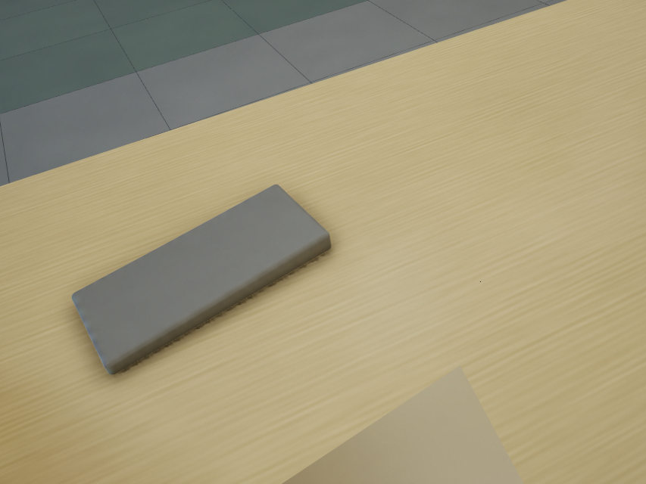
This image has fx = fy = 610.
Where along the depth axis is the point at (x=116, y=317), counting from the camera, in centimetres? -> 22.4 cm
Is the point at (x=502, y=279) in excess of 10 cm from the lens? -> yep
How far off is the point at (x=293, y=169) from whoever took this picture, in centimetres? -> 28.9 cm
Quick one: depth of the point at (x=591, y=252), in centimetres? -> 22.6 cm
Could you estimate how far the point at (x=532, y=91) is from the camera, in centimetres? -> 31.3 cm
in the picture how much farther away the point at (x=151, y=184) is than the point at (x=135, y=470)
Use centimetres. -> 11.0 cm
Find the distance between the point at (x=293, y=169) and the point at (x=135, y=470). Use centimetres. -> 15.2 cm
